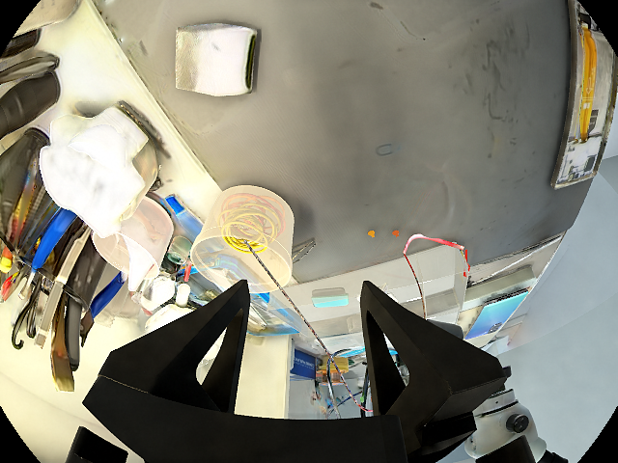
Question: how far away is the small white rectangle at pixel (203, 64) from the camera in this shot
Reply in plain English.
Answer: The camera is 93 millimetres from the small white rectangle at pixel (203, 64).

Question: Compare the depth of the spot at pixel (240, 149) and the spot at pixel (504, 356); which is closer to the camera? Reply in plain English.
Answer: It's the spot at pixel (240, 149).

Question: Distance from camera: which is greater, the spot at pixel (297, 11) or the spot at pixel (571, 148)? Reply in plain English.
Answer: It's the spot at pixel (571, 148).

Question: Work out how far the spot at pixel (108, 159) is from the small white rectangle at pixel (203, 64). Reply in plain English.
Answer: Around 74 millimetres, point to point.

Question: Work out how far the spot at pixel (571, 148) is from the spot at pixel (297, 11). Reply in plain English.
Answer: Around 221 millimetres, point to point.

Question: How far off is the spot at pixel (127, 35) from whoever took this picture? Reply in plain English.
Answer: Around 77 millimetres.

Question: Give me the range from the camera to the spot at pixel (377, 329). Reply in plain English.
Answer: Roughly 100 millimetres.

Question: the depth at the spot at pixel (108, 159)? Reply in plain English.
Answer: It's 100 millimetres away.

